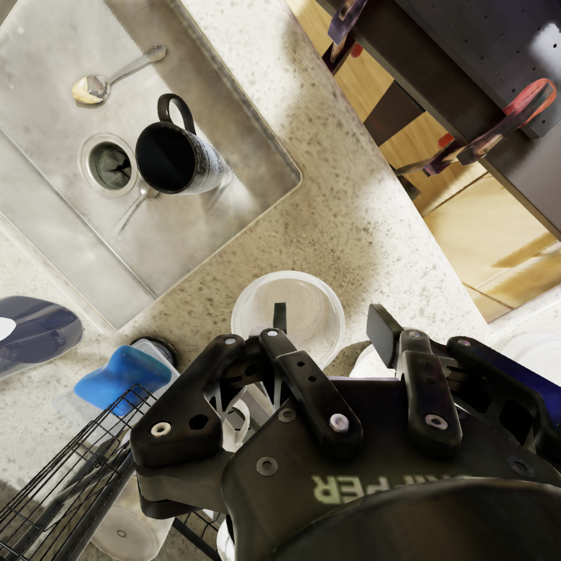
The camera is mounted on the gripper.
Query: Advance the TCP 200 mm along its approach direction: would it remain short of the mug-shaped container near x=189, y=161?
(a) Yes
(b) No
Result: (a)
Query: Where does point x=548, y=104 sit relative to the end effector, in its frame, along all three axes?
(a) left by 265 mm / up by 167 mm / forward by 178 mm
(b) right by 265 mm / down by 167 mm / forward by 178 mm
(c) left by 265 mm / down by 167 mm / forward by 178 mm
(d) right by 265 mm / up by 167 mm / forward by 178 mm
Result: (d)
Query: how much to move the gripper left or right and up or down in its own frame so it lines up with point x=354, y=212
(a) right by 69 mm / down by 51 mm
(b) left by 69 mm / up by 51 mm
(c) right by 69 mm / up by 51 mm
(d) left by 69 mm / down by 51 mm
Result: (c)
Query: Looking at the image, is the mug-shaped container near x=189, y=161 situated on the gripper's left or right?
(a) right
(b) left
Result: (b)
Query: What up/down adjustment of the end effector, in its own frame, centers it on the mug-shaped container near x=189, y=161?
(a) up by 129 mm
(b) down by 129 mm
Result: (a)
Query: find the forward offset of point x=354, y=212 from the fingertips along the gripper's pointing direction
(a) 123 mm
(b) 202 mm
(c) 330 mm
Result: (b)
